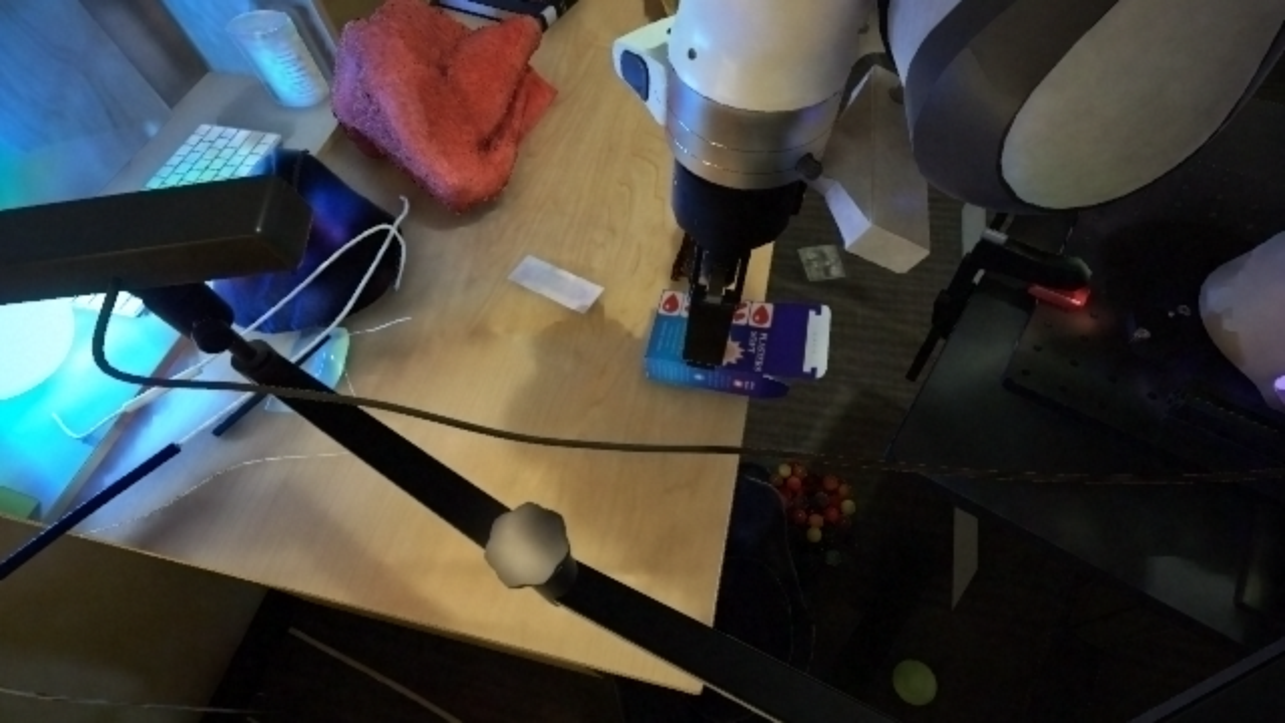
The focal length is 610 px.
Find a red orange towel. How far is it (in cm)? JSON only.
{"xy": [438, 73], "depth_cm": 62.4}
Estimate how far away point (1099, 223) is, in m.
0.510
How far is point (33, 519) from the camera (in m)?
0.497
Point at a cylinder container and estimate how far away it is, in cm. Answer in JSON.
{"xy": [282, 77], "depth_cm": 73.6}
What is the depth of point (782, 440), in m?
1.286
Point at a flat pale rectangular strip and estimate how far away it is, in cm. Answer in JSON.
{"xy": [535, 268], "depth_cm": 60.6}
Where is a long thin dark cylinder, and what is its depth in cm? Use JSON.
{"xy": [9, 567], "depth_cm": 46.5}
